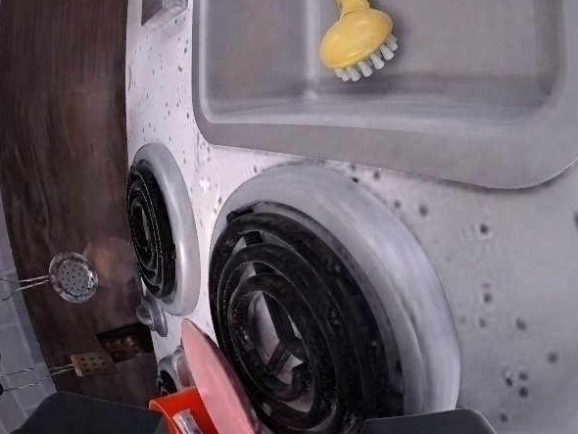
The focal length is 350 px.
What is the depth value of the yellow dish brush @ (x=346, y=35)?

14.2 centimetres

What is the depth value of the slotted spatula @ (x=79, y=370)?

28.3 centimetres

What is the depth value of the stove knob @ (x=146, y=308)?

32.0 centimetres

